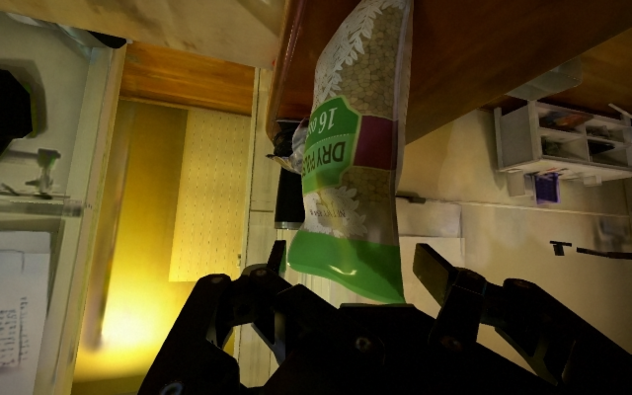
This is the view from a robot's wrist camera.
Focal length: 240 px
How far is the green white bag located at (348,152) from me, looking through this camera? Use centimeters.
14.5 cm
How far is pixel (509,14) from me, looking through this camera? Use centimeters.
18.8 cm
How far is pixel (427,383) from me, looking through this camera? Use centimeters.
6.5 cm
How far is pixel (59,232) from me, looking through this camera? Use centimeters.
125.7 cm
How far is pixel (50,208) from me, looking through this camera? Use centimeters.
127.2 cm
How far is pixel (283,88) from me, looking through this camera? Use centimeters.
29.9 cm
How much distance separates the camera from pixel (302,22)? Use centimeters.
20.3 cm
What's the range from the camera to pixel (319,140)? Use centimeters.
16.0 cm
